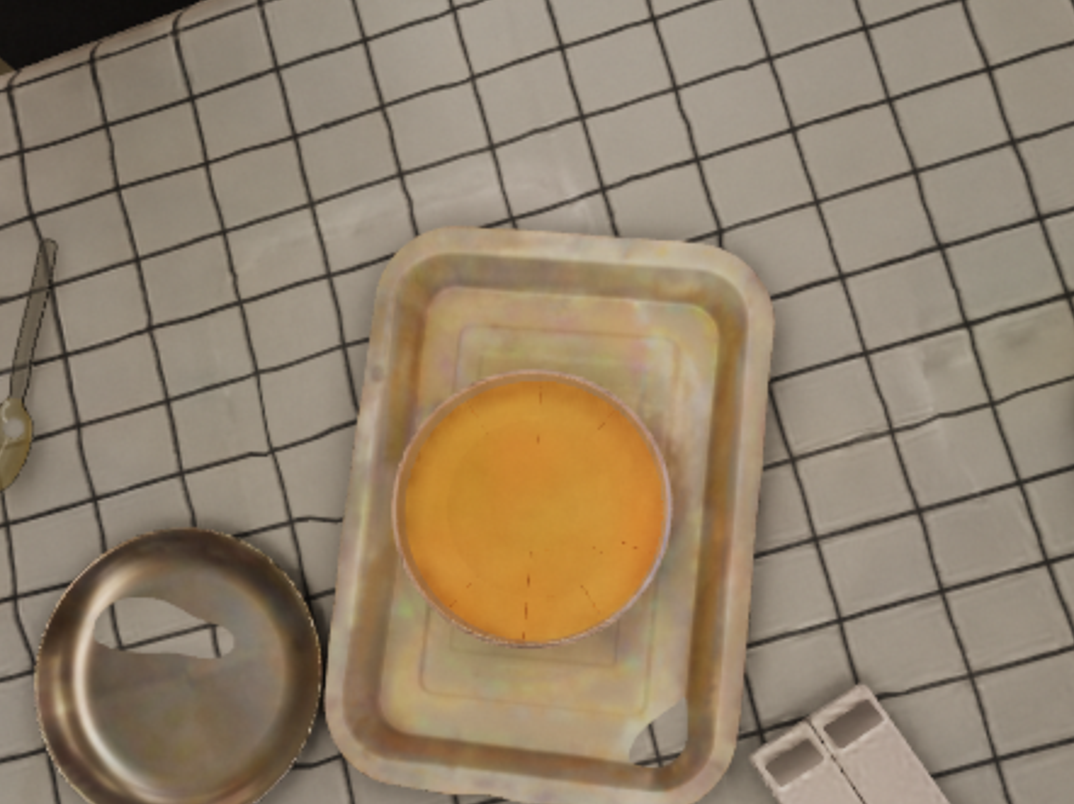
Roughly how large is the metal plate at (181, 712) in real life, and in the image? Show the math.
Physical span: about 14.0 cm
Edge pixels: (71, 786), (285, 573)
Apparent span = sqrt((285 - 71)^2 + (786 - 573)^2) = 302 px
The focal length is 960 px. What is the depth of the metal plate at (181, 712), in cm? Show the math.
Depth = focal length * physical span / apparent span = 960 * 14.0 / 302 = 44.5 cm
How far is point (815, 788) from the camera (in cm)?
41.3
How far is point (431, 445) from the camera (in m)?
0.414
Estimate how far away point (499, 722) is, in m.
0.444
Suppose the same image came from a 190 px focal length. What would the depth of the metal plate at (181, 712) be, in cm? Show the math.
Depth = focal length * physical span / apparent span = 190 * 14.0 / 302 = 8.8 cm
